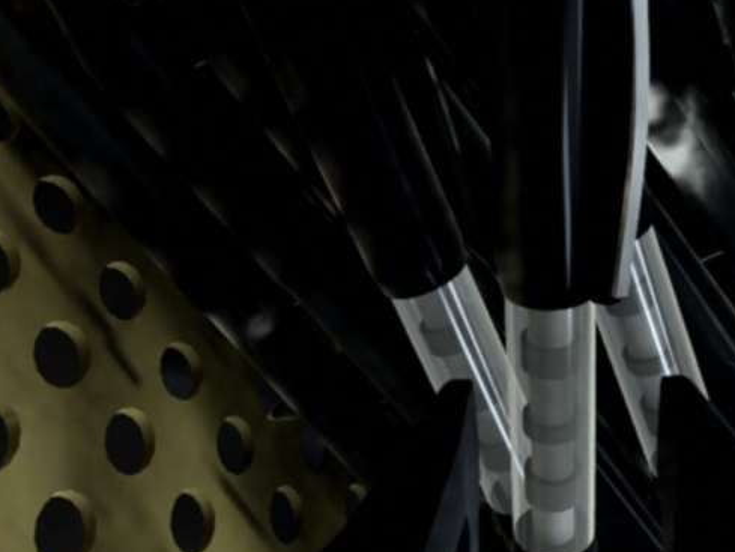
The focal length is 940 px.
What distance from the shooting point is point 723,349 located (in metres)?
0.12

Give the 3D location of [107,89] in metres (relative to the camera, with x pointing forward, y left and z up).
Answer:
(0.118, 0.031, 0.023)

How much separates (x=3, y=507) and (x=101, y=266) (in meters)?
0.04

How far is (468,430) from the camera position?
10.1 centimetres

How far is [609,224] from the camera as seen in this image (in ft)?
0.30

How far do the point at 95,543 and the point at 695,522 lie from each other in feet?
0.24

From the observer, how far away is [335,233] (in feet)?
0.42

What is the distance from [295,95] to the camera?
0.10 m

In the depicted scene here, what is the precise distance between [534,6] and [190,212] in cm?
5.9

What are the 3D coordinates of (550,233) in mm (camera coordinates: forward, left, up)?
(95, -19, 4)

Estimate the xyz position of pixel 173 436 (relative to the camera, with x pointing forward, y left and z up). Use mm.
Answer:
(139, 26, -22)

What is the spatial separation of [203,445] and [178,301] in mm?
22

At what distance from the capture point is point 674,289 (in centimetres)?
11.8

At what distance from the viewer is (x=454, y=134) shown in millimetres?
114

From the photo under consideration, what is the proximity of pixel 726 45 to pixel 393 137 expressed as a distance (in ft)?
0.13

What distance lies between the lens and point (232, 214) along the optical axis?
0.401 feet

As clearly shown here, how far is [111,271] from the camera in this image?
193 mm
